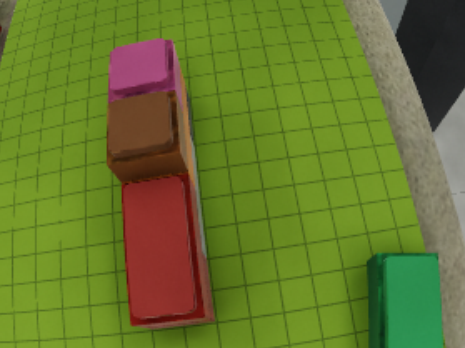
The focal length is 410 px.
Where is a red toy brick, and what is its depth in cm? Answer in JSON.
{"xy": [155, 213], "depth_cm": 16.9}
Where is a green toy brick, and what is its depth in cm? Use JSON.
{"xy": [397, 323], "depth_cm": 16.6}
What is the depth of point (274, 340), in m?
0.19
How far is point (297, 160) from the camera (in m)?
0.22
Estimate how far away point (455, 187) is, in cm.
96.1
